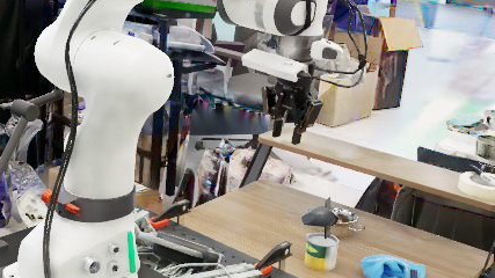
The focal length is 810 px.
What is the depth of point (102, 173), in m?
1.214
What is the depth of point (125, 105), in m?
1.132
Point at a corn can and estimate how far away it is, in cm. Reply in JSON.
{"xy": [327, 263], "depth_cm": 164.9}
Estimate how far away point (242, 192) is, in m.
2.030
